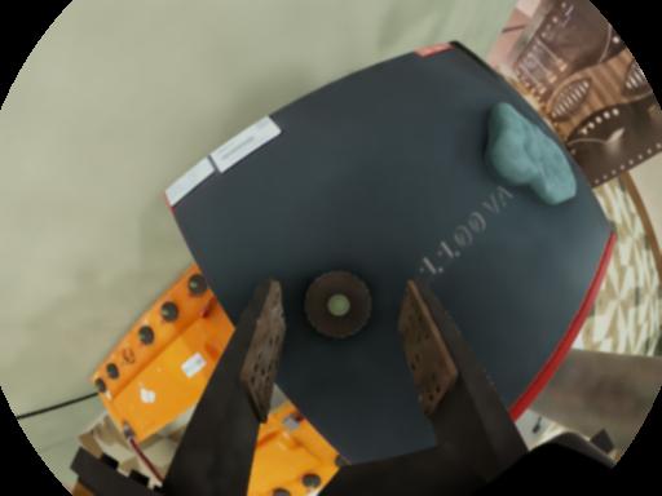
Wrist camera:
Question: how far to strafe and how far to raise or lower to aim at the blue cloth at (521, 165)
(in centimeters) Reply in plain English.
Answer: About 12.3 centimeters right and 5.9 centimeters up.

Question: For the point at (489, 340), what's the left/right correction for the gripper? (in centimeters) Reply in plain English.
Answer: Roughly 9.7 centimeters right for the point at (489, 340).

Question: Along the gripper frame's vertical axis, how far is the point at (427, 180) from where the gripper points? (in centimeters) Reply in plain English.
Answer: Estimate: 4.0 centimeters up.

